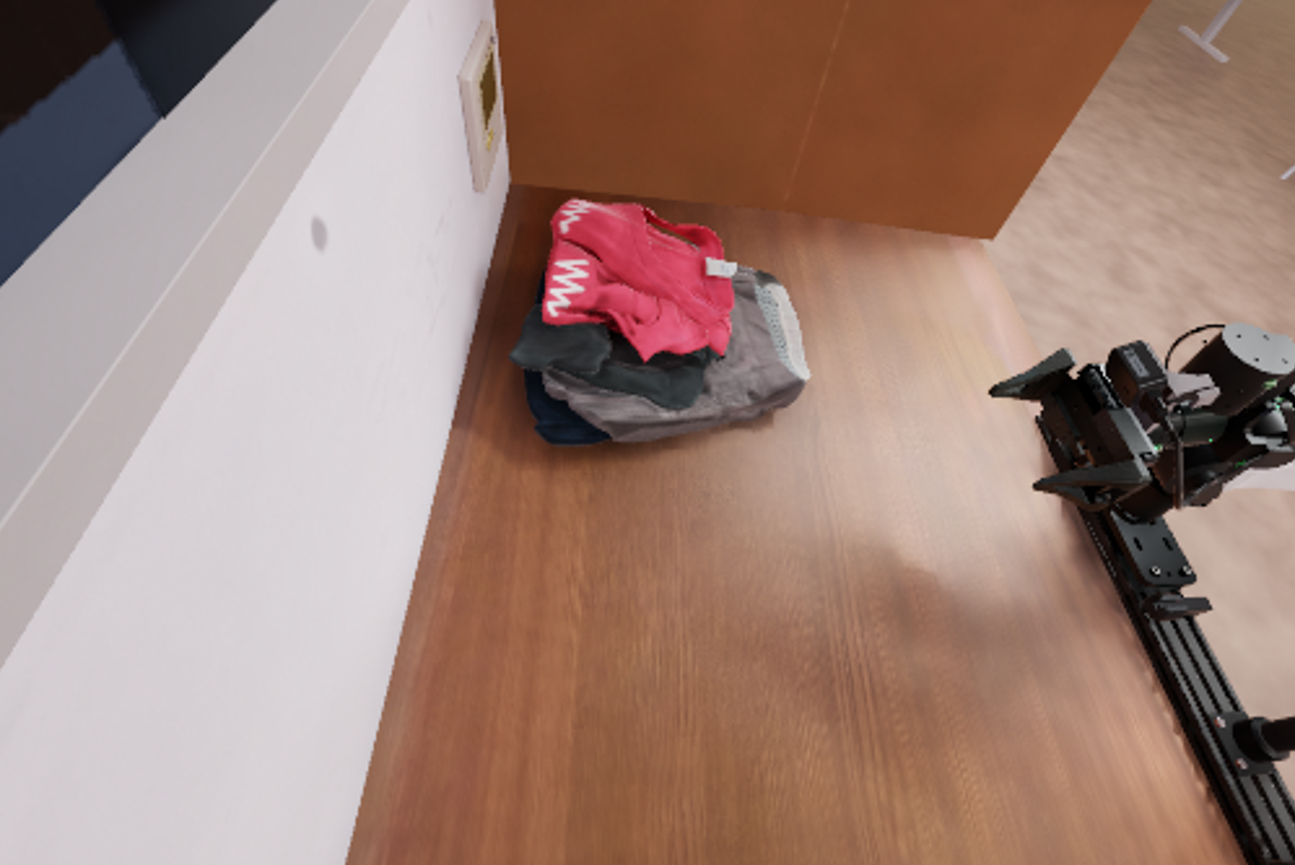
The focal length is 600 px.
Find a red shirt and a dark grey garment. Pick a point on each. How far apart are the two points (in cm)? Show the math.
Red shirt: at (598, 284), depth ≈ 65.3 cm
Dark grey garment: at (678, 377), depth ≈ 64.5 cm
Difference across the image ≈ 13.5 cm
Depth difference = 65.3 − 64.5 = 0.8 cm
Straight-line distance = √(difference across the image² + depth difference²) = √(13.5² + 0.8²) = 13.5 cm
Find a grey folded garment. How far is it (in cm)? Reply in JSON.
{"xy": [764, 341], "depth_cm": 74.9}
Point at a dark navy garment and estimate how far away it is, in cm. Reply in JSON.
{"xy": [556, 419], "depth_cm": 62.4}
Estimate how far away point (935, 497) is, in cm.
71.0
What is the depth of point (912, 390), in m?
0.81
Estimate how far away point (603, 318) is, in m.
0.64
